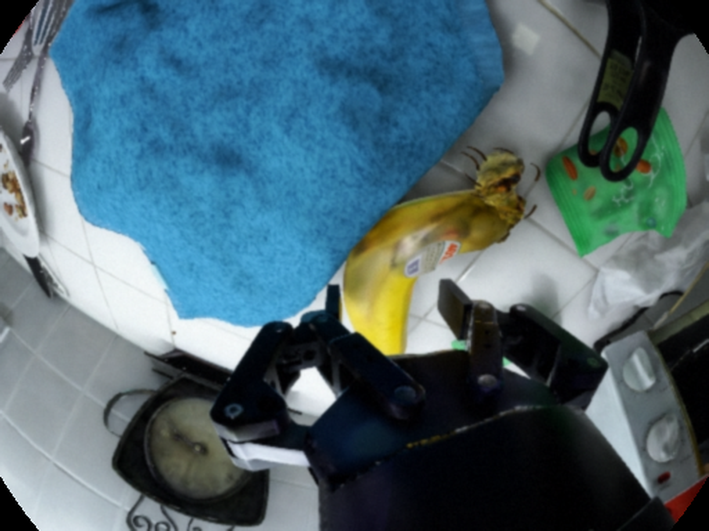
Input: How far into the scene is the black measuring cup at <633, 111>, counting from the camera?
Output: ~5.9 centimetres
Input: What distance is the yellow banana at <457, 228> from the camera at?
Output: ~13.9 centimetres
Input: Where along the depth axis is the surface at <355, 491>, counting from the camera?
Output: ~4.0 centimetres
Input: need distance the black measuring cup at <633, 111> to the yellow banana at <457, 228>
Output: ~10.5 centimetres
